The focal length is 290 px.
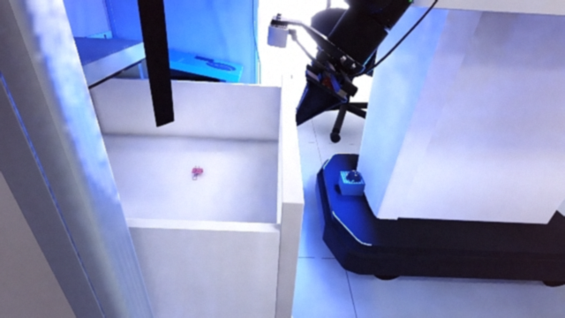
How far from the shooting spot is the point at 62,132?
0.432ft

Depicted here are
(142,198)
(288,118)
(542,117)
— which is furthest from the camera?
(542,117)

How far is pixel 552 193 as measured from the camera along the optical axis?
0.831m

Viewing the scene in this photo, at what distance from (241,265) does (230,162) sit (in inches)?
11.25

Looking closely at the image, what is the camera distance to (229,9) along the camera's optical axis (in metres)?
1.216

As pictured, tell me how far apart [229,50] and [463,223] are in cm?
111.3

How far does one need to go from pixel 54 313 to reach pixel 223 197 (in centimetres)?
23.3

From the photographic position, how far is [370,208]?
36.05 inches

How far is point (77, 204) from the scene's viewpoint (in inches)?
5.86

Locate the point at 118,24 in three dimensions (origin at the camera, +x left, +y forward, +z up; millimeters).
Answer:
(696, 1241, 572)

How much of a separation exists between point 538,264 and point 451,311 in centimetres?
27.8

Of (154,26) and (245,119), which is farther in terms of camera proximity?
(245,119)

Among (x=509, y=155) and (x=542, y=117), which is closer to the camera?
(x=542, y=117)

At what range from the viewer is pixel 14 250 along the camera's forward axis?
0.164m

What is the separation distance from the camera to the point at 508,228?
2.853 ft

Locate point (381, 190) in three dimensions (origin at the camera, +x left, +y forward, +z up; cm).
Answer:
(-28.5, 83.8, -9.0)

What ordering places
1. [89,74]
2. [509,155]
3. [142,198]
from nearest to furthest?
[89,74], [142,198], [509,155]

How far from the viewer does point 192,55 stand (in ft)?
4.187

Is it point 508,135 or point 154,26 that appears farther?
point 508,135

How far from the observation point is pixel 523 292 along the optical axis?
846 mm

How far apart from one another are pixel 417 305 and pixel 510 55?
2.161 feet

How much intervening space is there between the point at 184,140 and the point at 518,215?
0.968 m

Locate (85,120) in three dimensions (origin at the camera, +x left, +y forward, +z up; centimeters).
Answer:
(9.8, 14.6, 1.9)
